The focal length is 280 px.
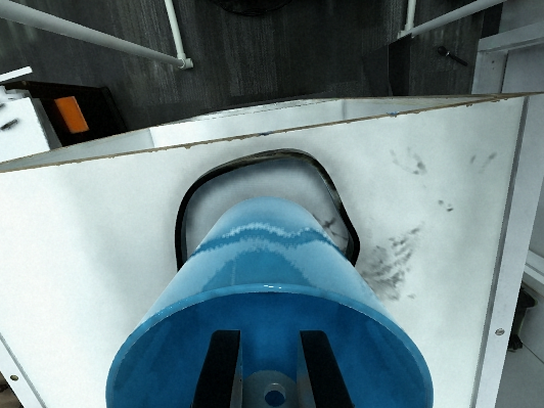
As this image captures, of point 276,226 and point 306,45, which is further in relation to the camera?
point 306,45

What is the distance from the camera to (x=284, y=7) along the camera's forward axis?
4.253ft

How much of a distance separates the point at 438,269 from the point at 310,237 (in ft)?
0.348

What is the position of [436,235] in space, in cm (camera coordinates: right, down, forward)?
(8.3, 1.6, 14.6)

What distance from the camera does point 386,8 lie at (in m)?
1.310

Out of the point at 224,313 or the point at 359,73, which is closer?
the point at 224,313

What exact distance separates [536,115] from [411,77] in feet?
5.013

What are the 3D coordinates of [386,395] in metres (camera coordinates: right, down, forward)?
(0.033, 0.055, 0.082)

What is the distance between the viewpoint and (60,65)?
1.351m

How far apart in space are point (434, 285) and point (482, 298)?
0.029 m

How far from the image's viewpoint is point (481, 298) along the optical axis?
160mm

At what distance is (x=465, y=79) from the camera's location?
1.423 m

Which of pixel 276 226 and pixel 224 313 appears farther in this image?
pixel 224 313

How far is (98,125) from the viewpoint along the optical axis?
4.227ft

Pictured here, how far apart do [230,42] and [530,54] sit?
133.3 cm

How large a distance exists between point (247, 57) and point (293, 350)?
4.821 feet

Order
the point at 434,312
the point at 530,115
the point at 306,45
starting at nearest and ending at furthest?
the point at 530,115 → the point at 434,312 → the point at 306,45

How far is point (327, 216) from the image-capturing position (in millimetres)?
141

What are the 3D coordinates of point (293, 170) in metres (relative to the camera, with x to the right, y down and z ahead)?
(0.010, -0.016, 0.132)

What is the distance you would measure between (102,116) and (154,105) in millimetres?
249

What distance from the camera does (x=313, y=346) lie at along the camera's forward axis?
64mm

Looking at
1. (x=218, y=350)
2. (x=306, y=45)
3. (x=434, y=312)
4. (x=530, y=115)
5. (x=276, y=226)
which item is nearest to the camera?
(x=218, y=350)

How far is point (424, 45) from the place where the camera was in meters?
1.367
